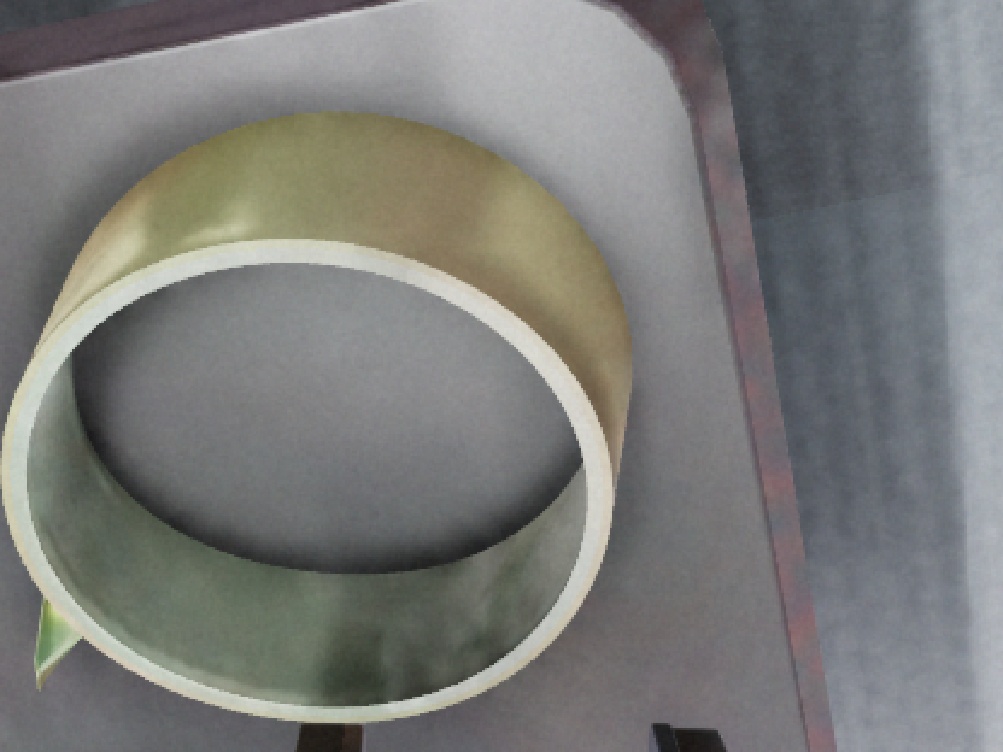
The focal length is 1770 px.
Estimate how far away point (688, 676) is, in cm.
28.7
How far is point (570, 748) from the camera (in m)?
0.30
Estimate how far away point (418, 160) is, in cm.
22.2
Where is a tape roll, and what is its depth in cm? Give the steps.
Location: (389, 186)
Endpoints: (22, 377), (621, 453)
Size in the image = √((621 - 22)² + (453 - 377)²) = 604 px
Physical size ≈ 7.7 cm
Depth = focal length · physical size / size in the image = 1770 · 7.7 / 604 = 22.6 cm
